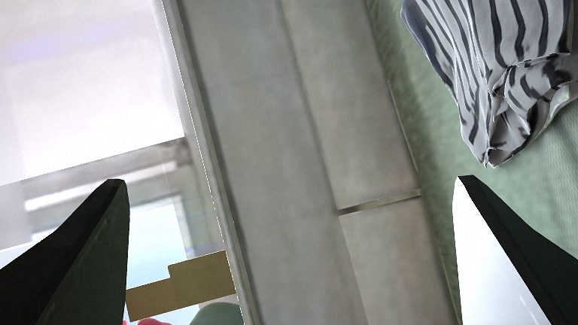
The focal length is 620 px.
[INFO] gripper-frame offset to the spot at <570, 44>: right: 21.5 centimeters, down: 3.7 centimeters, forward: 32.7 centimeters
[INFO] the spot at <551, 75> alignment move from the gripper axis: right: 20.7 centimeters, down: 6.3 centimeters
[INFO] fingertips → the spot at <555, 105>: 43.5 centimeters
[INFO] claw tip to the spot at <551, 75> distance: 39.7 centimeters
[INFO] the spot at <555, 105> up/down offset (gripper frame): down: 9.8 centimeters
